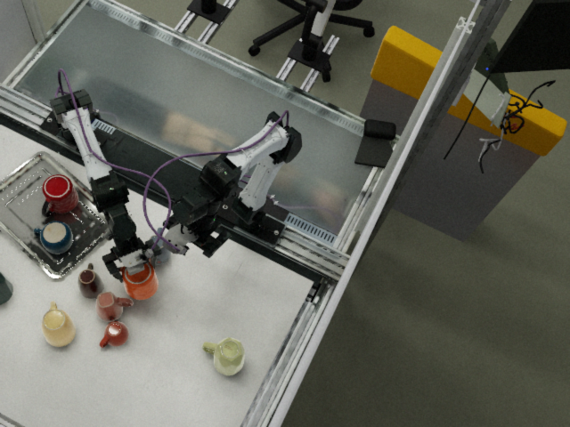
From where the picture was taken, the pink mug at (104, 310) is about 1.78 metres away.
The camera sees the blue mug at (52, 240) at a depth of 1.85 metres.
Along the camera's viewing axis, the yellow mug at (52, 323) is 1.72 metres out.
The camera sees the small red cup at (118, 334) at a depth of 1.77 metres.
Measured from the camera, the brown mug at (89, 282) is 1.79 metres away.
